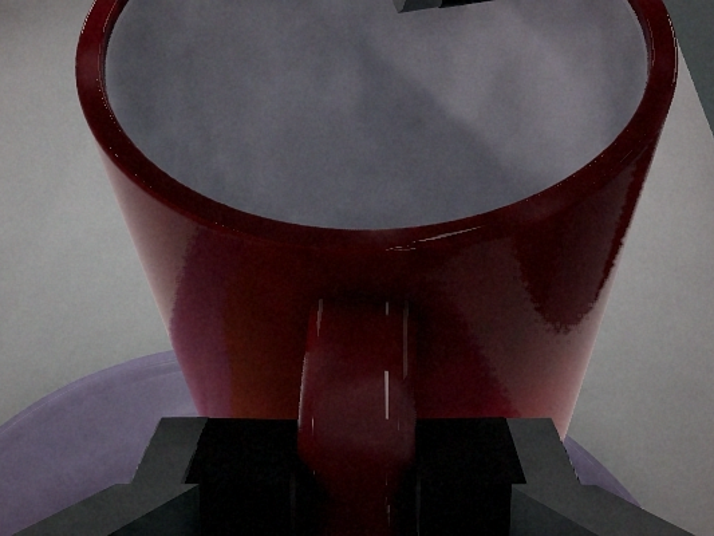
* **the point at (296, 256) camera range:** 10.1 centimetres
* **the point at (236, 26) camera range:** 15.3 centimetres
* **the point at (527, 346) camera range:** 12.1 centimetres
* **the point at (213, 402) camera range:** 14.3 centimetres
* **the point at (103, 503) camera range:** 8.5 centimetres
